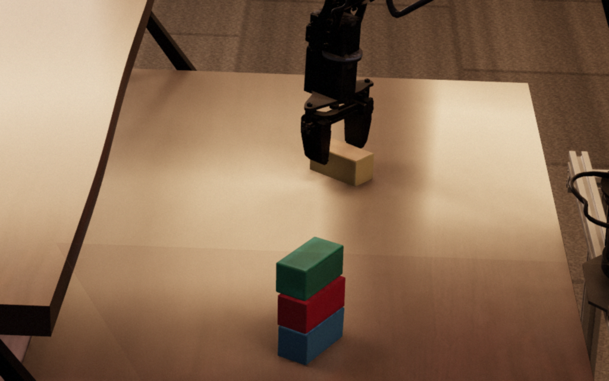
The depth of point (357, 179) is one hundred eighty-two centimetres.
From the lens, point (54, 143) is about one hundred fifty-nine centimetres away.
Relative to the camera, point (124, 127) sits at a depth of one hundred ninety-four centimetres.
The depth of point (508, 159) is one hundred ninety centimetres.
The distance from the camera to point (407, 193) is one hundred eighty-two centimetres.
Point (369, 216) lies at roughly one hundred seventy-seven centimetres from the camera.
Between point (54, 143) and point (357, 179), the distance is thirty-six centimetres.
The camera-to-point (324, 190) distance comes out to one hundred eighty-two centimetres.
